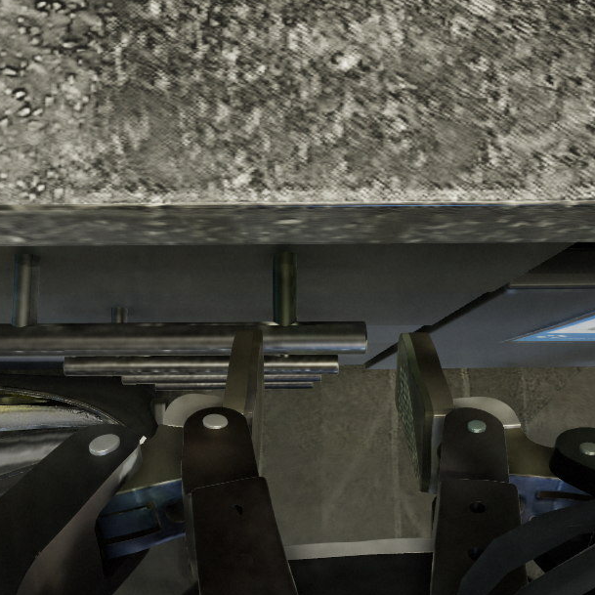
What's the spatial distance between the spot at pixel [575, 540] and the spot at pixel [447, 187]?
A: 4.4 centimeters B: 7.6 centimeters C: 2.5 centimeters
B
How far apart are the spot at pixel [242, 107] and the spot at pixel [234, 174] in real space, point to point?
1.6 centimeters
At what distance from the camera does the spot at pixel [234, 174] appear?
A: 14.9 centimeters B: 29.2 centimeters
A
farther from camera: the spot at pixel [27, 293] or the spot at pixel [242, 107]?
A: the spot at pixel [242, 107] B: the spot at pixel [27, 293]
B
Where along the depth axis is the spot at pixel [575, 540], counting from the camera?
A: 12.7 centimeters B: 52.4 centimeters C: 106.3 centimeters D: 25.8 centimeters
A
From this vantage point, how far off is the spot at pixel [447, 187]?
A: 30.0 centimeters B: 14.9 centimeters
B
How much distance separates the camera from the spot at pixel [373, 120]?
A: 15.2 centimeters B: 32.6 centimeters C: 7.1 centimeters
A
